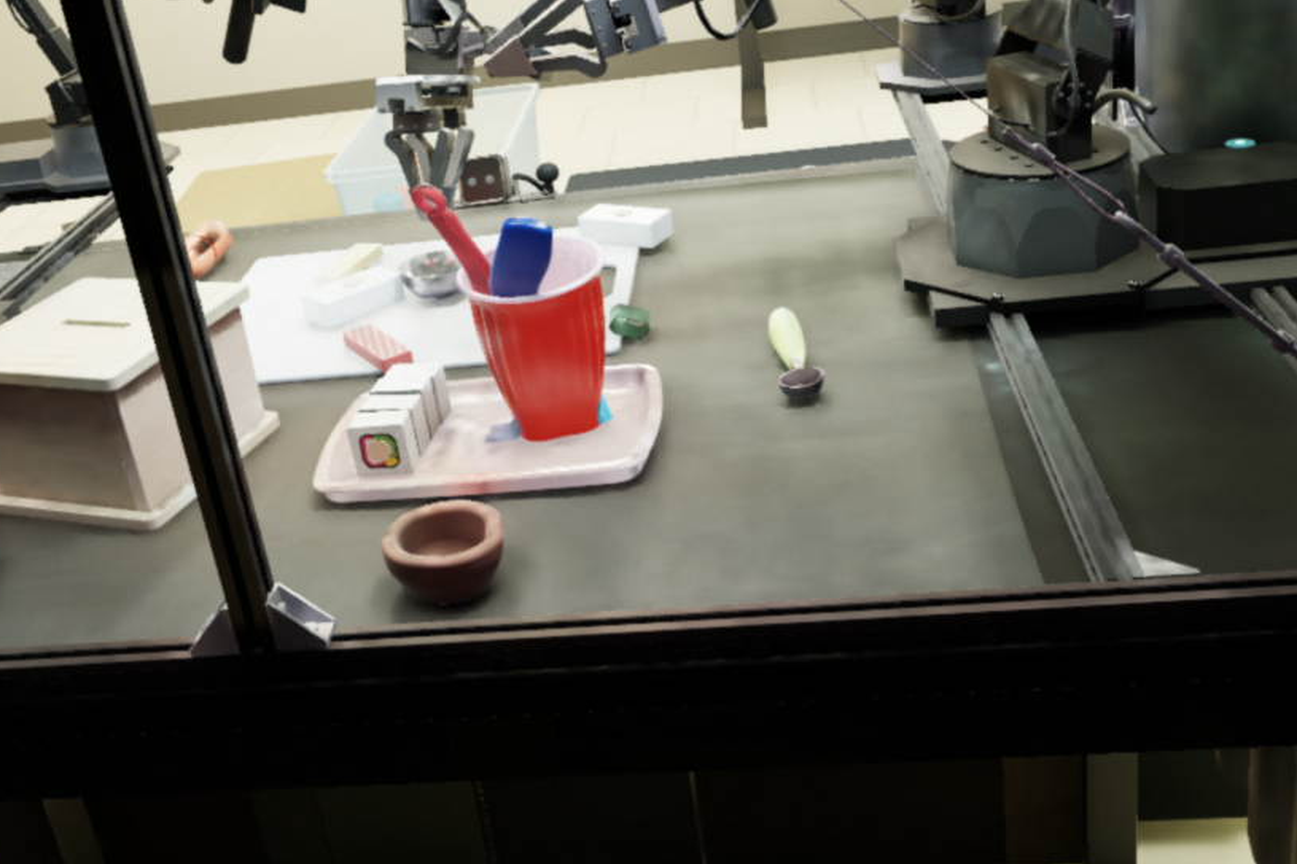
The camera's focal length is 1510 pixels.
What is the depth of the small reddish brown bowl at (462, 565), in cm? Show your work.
True size: about 6.7 cm
Edges: (381, 552), (502, 552)
Size in the image = 502 - 381 = 121 px
Depth = focal length * true size / size in the image = 1510 * 6.7 / 121 = 83.6 cm
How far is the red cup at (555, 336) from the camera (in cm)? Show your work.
True size: about 7.9 cm
Edges: (482, 350), (604, 328)
Size in the image = sqrt((604 - 482)^2 + (350 - 328)^2) = 124 px
Depth = focal length * true size / size in the image = 1510 * 7.9 / 124 = 96.2 cm
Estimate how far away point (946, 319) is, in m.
1.03
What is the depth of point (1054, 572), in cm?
77.6
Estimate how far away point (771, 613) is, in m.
0.75
